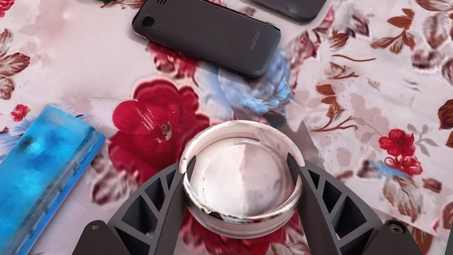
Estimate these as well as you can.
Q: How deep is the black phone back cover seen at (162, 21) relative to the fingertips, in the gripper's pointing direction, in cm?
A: 10.9 cm forward.
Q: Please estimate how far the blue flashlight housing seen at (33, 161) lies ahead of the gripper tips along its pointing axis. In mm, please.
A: Approx. 6 mm.
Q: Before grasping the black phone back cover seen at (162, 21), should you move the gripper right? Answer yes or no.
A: no
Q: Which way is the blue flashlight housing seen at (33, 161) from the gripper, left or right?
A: I'm going with left.
